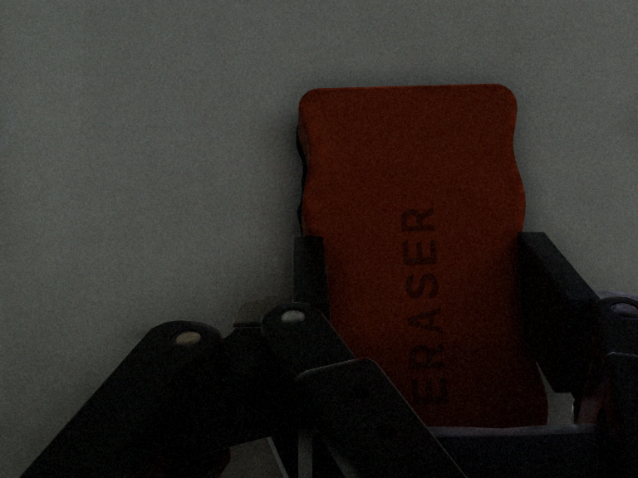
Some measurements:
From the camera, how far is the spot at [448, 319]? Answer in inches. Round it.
6 inches
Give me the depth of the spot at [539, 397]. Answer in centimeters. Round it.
16 centimeters
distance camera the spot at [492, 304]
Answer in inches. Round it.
6 inches
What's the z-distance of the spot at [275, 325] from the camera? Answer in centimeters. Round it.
12 centimeters
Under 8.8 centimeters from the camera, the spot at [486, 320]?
no
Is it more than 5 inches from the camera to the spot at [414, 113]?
yes
